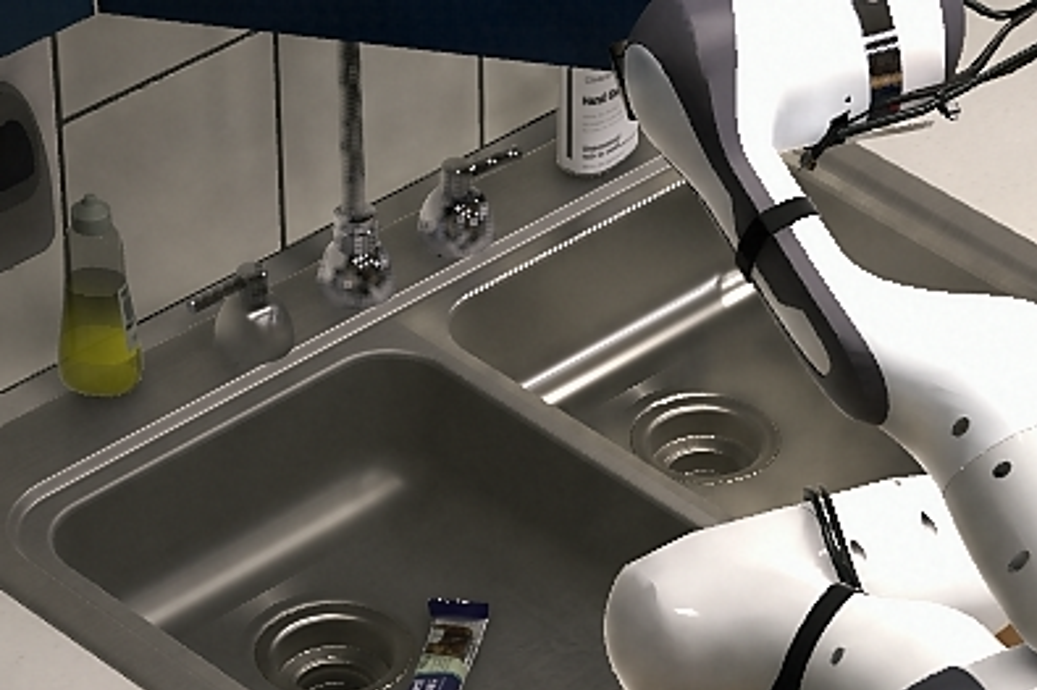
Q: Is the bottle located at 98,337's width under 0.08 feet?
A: No.
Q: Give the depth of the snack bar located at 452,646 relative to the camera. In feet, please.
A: That's 13.0 feet.
